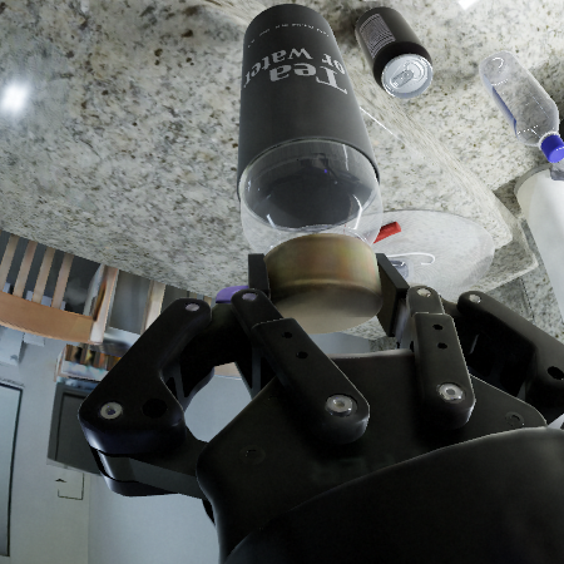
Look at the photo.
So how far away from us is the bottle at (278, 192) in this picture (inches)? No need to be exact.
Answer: It's 6 in away.
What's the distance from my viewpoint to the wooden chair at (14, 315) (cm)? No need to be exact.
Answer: 67 cm.
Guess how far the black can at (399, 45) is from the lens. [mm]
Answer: About 309 mm from the camera.
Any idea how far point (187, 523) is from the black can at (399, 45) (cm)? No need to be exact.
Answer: roughly 195 cm
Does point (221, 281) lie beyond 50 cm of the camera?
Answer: yes
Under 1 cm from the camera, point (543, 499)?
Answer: no
